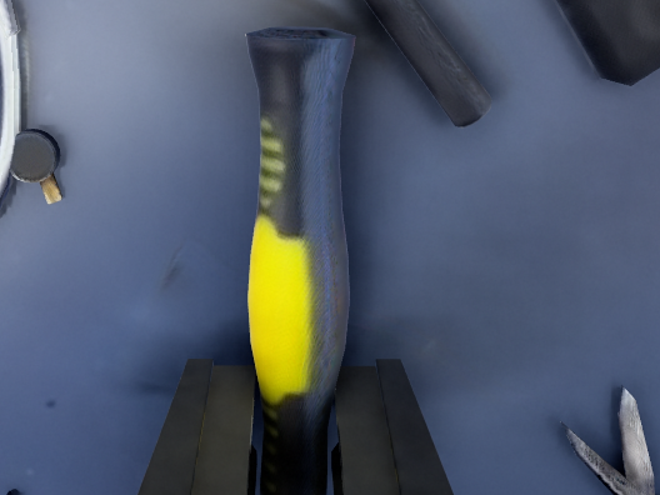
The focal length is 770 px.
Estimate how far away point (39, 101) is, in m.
0.147
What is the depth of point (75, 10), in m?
0.143
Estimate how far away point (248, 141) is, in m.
0.148
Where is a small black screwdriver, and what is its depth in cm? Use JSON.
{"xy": [401, 5], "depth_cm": 13.5}
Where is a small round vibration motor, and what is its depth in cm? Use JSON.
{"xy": [41, 154], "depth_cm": 14.5}
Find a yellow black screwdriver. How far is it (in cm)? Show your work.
Pixel: (304, 88)
Edges: (249, 281), (348, 281)
Size in the image = 348 - 249 = 99 px
True size ≈ 1.6 cm
Distance from the camera = focal length · true size / size in the image = 770 · 1.6 / 99 = 12.4 cm
